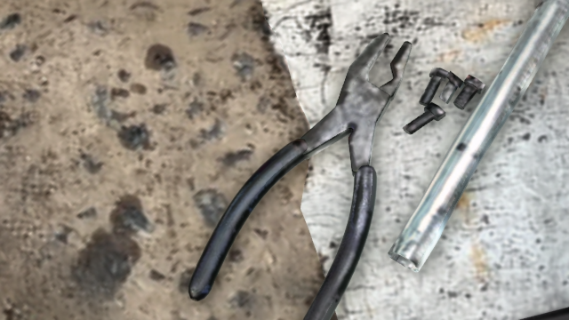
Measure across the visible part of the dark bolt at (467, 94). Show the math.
Physical size ≈ 1.7 cm
Edges: (458, 108), (478, 79)
Apparent size = sqrt((478 - 458)^2 + (108 - 79)^2) = 35 px
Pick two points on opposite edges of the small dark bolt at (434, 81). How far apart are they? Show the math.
Physical size ≈ 2.0 cm
Edges: (423, 105), (442, 68)
Apparent size = sqrt((442 - 423)^2 + (105 - 68)^2) = 42 px
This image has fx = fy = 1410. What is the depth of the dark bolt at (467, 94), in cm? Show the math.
Distance from the camera = focal length * physical size / apparent size = 1410 * 1.7 / 35 = 68.5 cm
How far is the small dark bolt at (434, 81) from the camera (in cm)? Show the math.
Distance from the camera = focal length * physical size / apparent size = 1410 * 2.0 / 42 = 67.1 cm
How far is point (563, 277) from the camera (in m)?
0.659
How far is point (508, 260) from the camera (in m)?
0.664
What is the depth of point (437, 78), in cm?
69.2
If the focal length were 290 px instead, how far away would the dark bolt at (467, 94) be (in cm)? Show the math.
Distance from the camera = focal length * physical size / apparent size = 290 * 1.7 / 35 = 14.1 cm
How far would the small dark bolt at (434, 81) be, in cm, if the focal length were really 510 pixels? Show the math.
Distance from the camera = focal length * physical size / apparent size = 510 * 2.0 / 42 = 24.3 cm
